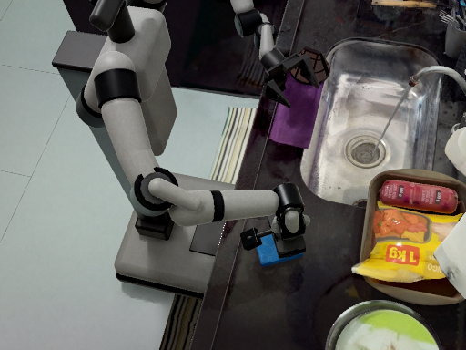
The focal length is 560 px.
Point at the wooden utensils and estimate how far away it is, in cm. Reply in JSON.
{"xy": [415, 4], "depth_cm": 167.5}
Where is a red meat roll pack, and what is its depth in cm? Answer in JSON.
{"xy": [407, 198], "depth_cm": 139.3}
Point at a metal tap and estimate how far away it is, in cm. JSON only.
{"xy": [450, 73], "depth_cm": 133.1}
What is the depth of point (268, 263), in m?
1.384
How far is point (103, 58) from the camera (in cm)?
111.6
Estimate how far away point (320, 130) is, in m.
1.769
